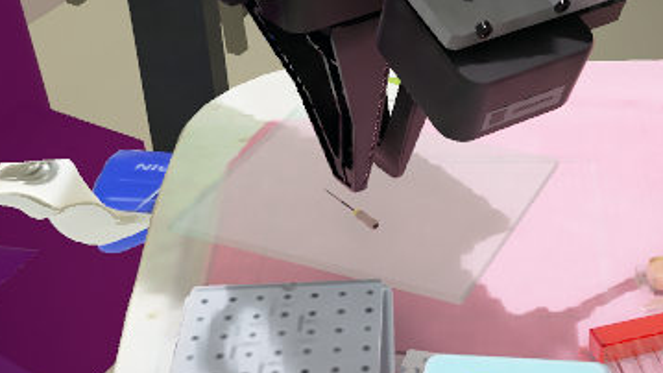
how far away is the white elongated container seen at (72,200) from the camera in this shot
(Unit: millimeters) 484 mm.
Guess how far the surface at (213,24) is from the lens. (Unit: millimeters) 749 mm.
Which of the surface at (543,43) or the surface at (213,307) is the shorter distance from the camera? The surface at (543,43).
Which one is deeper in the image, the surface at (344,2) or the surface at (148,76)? The surface at (148,76).
